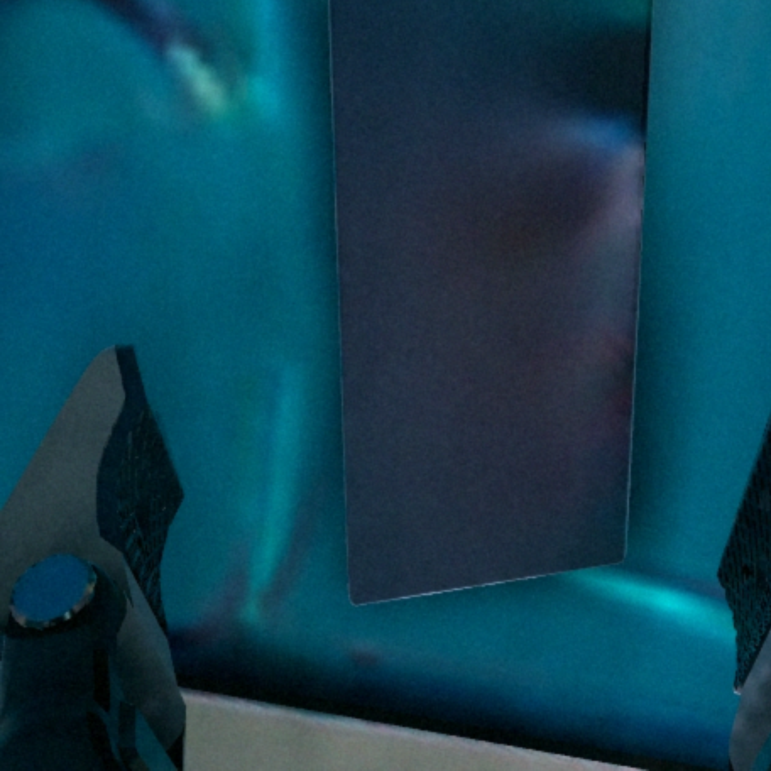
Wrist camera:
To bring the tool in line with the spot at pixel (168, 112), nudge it left.
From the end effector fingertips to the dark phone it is 22 millimetres.
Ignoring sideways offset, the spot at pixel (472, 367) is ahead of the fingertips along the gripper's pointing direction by 13 millimetres.
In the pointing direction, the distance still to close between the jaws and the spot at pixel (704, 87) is 41 millimetres.
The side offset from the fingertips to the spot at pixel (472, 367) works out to 3 millimetres to the right.
